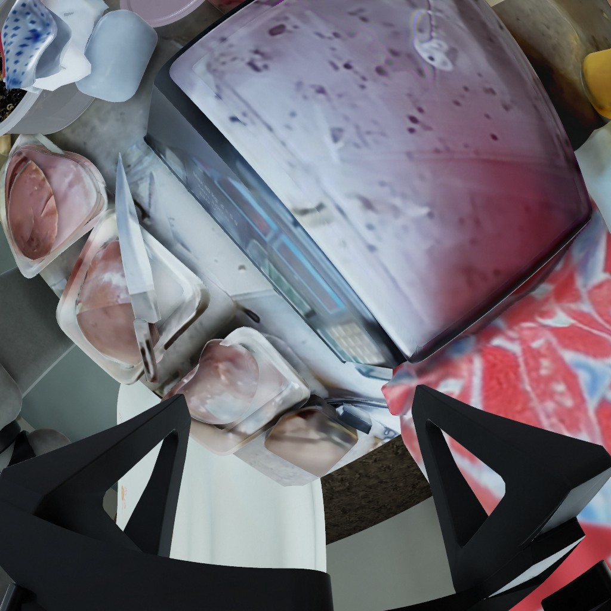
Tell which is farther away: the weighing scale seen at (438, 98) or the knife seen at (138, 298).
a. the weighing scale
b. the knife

b.

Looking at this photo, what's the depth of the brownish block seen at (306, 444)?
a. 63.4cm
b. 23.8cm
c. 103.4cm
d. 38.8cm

d.

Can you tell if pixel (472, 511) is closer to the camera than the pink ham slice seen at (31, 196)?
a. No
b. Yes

b.

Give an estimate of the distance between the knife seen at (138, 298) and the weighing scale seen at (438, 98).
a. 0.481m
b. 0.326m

b.

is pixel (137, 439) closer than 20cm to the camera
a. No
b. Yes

b.

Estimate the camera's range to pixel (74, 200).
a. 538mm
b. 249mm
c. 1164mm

b.

